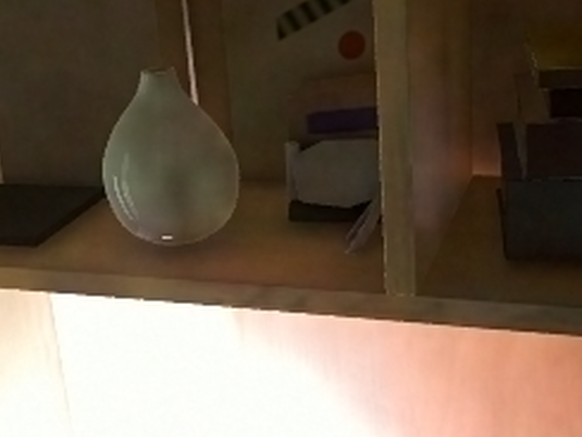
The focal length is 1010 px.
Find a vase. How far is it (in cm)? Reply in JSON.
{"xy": [144, 170], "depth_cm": 64.8}
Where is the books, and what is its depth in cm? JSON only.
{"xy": [528, 208], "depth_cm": 58.3}
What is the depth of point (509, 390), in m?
0.805
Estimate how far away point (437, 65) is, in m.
0.599
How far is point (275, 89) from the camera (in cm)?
75.9
